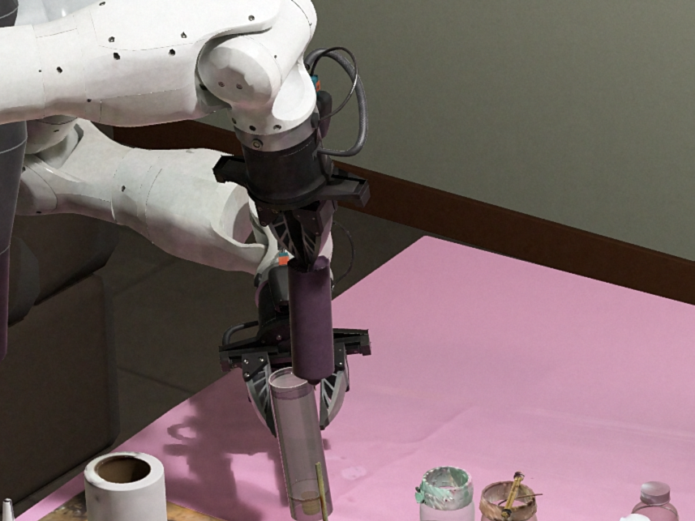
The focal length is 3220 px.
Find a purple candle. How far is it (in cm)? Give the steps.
Position in the image: (318, 319)
Endpoints: (290, 324), (332, 322)
Span in pixels = √((332 - 290)² + (324 - 322)²) = 42 px
Real span ≈ 3.9 cm
Depth = focal length × real span / span in pixels = 3220 × 3.9 / 42 = 299.0 cm
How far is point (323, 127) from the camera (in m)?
2.896
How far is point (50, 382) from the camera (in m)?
4.656
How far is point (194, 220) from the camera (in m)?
3.252
